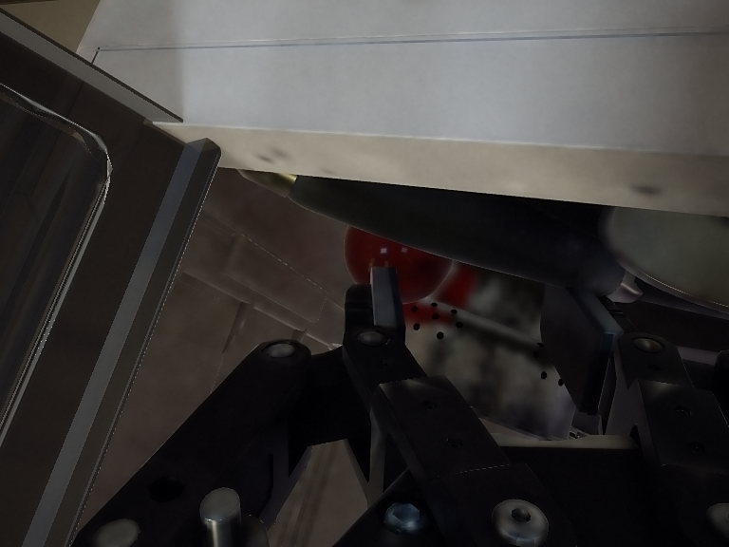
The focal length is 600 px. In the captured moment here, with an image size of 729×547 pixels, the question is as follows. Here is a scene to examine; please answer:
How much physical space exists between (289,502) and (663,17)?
23.6 cm

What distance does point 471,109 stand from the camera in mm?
85

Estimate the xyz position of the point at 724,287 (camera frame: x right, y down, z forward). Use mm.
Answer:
(91, 3, 152)

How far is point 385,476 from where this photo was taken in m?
0.100

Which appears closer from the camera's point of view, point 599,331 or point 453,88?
point 453,88

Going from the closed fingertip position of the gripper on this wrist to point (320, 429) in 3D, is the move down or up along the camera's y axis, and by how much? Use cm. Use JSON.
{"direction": "down", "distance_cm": 2.3}

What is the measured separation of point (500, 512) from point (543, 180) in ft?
0.153

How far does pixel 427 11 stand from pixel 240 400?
0.070 meters

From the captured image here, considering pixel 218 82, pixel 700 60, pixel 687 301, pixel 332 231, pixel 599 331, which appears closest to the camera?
pixel 700 60

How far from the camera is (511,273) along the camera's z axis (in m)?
0.148

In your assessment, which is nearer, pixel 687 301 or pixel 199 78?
pixel 199 78

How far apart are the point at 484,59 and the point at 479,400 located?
0.126 metres

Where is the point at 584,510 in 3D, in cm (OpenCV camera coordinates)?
(3.0, 3.3, 8.3)

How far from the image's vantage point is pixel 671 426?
9.1 cm

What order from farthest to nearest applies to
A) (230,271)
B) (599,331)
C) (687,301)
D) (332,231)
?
(332,231), (230,271), (687,301), (599,331)

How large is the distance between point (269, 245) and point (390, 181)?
104mm

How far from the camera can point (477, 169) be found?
91mm

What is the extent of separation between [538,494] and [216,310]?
0.145 metres

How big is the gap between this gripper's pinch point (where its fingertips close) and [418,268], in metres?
0.023

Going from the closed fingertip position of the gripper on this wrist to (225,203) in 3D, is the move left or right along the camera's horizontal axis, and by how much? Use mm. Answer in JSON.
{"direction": "left", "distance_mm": 71}

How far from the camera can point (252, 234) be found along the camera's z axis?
19.4cm

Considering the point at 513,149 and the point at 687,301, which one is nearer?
the point at 513,149

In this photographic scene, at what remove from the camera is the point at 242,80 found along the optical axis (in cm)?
10.7

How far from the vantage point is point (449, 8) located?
3.65 inches

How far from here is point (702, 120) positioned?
0.071m

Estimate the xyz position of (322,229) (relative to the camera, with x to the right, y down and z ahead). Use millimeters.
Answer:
(-16, -17, 226)

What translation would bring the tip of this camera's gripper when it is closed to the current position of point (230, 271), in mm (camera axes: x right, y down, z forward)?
(-71, -9, 20)
